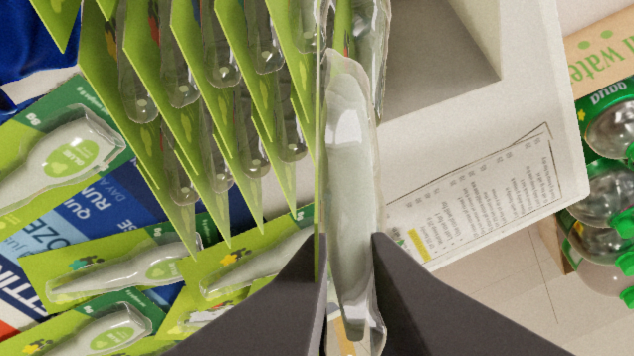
[INFO] camera-to-green glue packet at column 356, row 154 distance: 6.6 inches.
[INFO] range to the surface at column 163, row 173: 11.3 inches.
[INFO] closer to camera (the surface at column 401, row 55 vs the surface at column 507, row 343): The surface at column 507, row 343.
[INFO] the surface at column 203, row 305 distance from viewpoint: 19.8 inches.
[INFO] the surface at column 288, row 195 vs the surface at column 466, row 41 closest: The surface at column 288, row 195.
